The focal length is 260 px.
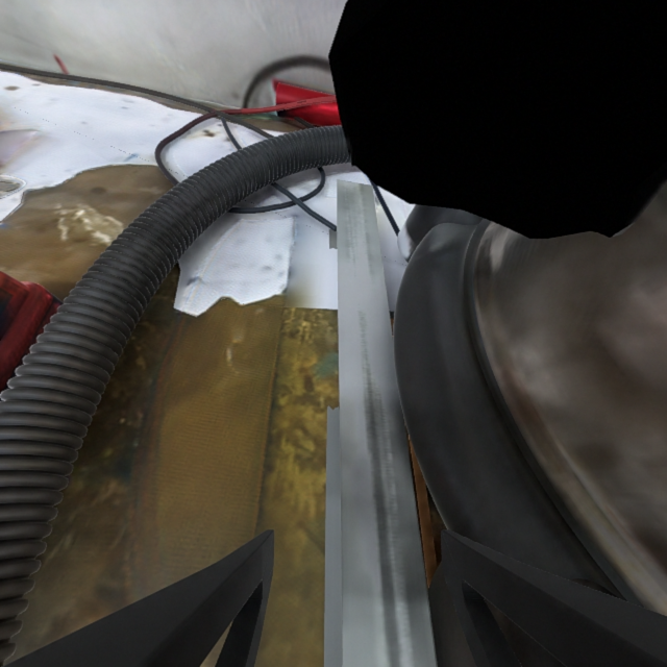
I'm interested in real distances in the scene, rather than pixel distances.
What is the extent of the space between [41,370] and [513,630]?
230mm

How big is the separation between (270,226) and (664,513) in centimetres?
30.8

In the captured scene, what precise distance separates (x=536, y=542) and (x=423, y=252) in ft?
0.508

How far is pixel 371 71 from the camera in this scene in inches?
0.64

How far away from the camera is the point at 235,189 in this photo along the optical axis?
25.5 centimetres

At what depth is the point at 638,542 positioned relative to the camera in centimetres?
7.7

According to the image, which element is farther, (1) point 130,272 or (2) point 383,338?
(1) point 130,272

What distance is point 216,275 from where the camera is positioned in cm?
23.4

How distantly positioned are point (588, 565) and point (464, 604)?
0.049 meters

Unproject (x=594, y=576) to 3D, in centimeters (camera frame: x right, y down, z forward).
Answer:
(8.8, 8.2, 8.6)

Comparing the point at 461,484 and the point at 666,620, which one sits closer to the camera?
the point at 666,620

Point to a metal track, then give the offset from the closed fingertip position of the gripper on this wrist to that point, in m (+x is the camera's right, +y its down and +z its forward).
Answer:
(370,527), offset (0.007, 0.006, 0.018)

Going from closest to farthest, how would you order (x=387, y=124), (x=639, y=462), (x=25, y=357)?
(x=387, y=124), (x=639, y=462), (x=25, y=357)

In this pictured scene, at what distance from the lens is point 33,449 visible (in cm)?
11.9

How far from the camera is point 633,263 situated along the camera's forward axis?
69 millimetres

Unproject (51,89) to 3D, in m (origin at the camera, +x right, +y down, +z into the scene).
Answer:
(-0.395, -0.343, 0.358)

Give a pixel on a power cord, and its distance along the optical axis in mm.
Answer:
(194,123), 350 mm

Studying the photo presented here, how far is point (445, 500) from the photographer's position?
0.107 metres

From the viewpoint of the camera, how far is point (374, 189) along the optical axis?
1.099 feet
